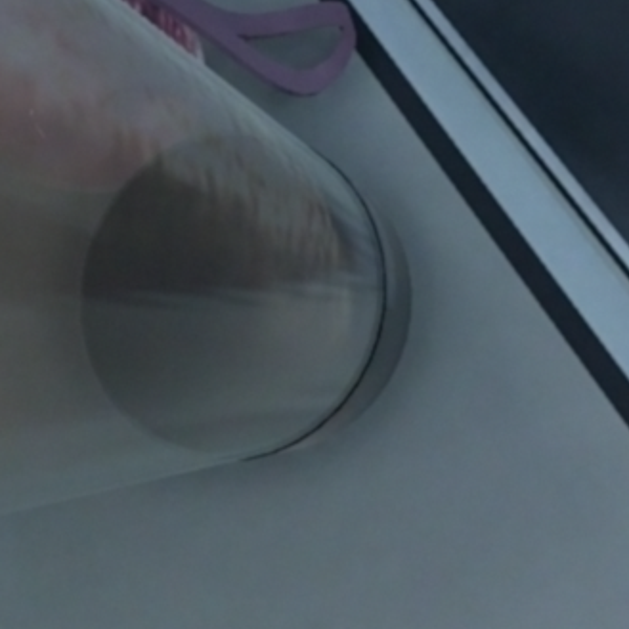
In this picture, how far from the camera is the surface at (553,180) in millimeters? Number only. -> 750
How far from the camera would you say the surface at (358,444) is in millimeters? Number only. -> 220
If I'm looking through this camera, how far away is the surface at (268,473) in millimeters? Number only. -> 226
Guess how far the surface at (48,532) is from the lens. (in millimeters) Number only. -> 244
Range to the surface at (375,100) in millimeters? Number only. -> 224
